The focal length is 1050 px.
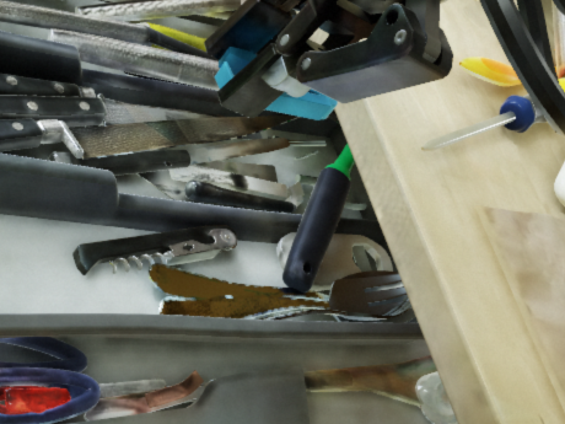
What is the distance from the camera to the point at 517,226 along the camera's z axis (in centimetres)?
60.1

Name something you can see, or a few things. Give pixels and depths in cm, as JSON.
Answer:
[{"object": "kitchen knife", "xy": [79, 109], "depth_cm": 71.2}]

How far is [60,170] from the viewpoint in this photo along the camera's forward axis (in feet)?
2.113

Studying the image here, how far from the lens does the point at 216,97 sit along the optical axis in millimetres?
814

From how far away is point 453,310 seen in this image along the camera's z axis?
0.527 meters

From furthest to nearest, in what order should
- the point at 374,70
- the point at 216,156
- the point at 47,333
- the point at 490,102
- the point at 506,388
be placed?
the point at 216,156
the point at 490,102
the point at 47,333
the point at 506,388
the point at 374,70

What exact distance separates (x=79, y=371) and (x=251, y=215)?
0.195m

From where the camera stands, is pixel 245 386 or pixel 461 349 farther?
pixel 245 386

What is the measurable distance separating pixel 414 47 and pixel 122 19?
0.452 metres

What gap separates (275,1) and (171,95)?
334 millimetres

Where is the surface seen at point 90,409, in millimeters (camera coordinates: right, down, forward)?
(-109, 112, 596)

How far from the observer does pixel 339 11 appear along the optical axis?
16.81 inches

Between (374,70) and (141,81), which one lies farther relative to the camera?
(141,81)

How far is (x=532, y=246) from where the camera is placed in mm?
597

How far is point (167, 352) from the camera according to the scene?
664mm

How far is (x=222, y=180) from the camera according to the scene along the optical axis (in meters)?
0.768

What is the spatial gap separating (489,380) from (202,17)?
478 millimetres

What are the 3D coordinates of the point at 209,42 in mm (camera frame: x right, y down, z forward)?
(-33, -77, 477)
